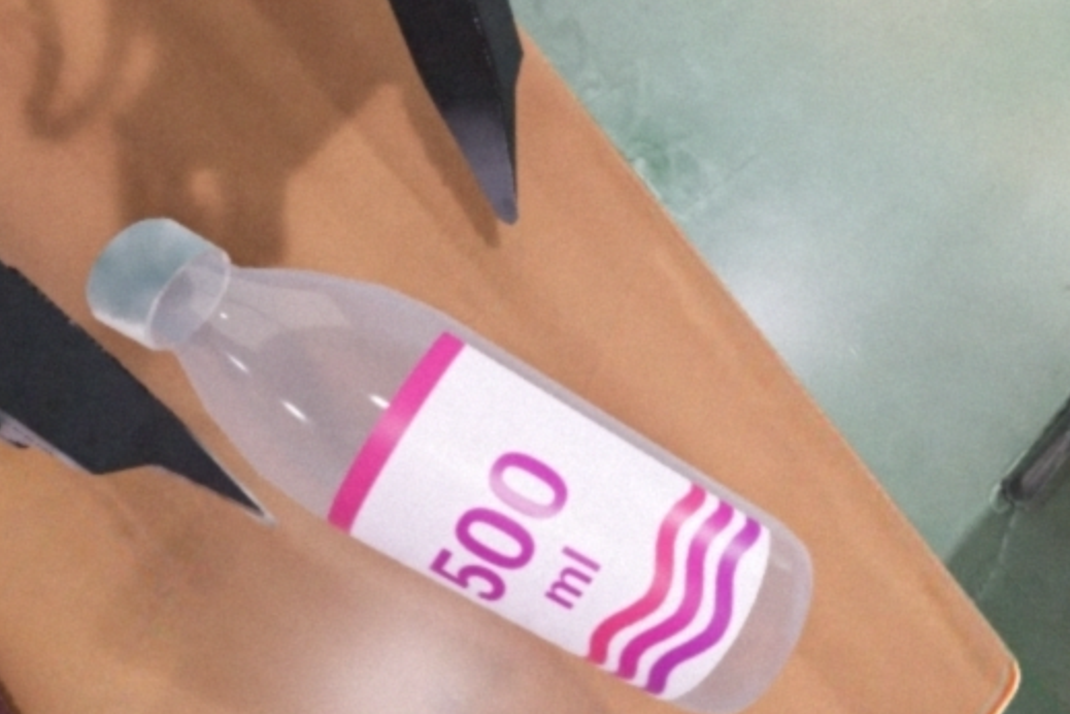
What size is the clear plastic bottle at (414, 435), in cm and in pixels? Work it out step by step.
True size ≈ 17.5 cm
Edges: (169, 284), (785, 663)
Size in the image = sqrt((785 - 169)^2 + (663 - 284)^2) = 723 px
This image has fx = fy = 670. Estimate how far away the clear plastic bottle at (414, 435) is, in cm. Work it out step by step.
Distance from the camera = focal length * true size / size in the image = 670 * 17.5 / 723 = 16.2 cm
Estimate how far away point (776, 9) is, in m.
1.197
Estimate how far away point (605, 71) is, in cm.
107.3
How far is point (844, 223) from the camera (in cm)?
117.4
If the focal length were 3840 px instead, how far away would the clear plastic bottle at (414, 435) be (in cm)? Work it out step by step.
Distance from the camera = focal length * true size / size in the image = 3840 * 17.5 / 723 = 92.9 cm
